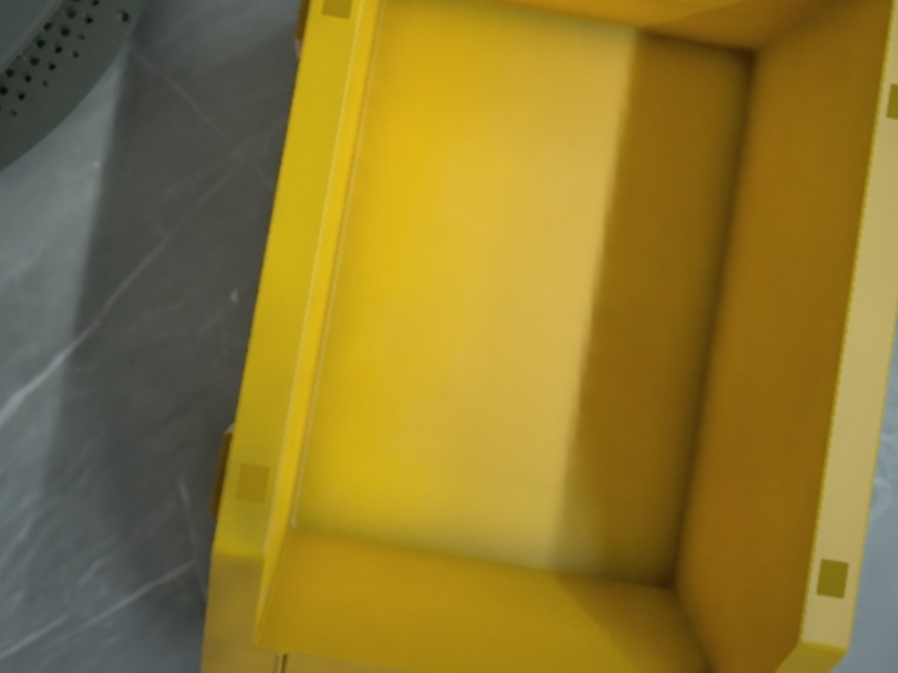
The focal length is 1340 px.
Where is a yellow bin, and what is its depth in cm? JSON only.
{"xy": [624, 285], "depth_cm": 33.0}
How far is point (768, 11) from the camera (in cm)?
30.4
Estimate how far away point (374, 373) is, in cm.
32.5
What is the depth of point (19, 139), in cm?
32.2
